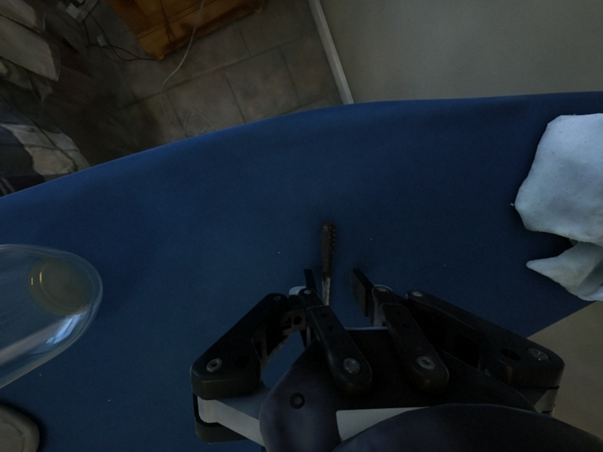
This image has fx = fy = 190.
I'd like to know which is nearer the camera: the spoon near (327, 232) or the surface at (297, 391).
surface at (297, 391)
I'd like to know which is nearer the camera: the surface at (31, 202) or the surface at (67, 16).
surface at (31, 202)
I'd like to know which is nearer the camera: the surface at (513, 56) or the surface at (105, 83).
surface at (513, 56)
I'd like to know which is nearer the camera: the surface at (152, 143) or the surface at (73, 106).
surface at (73, 106)
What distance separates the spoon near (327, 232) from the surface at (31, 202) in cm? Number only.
24.5
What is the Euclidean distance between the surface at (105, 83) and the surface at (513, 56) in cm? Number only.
150.1
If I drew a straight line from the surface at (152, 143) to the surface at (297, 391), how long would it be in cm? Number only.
130.0
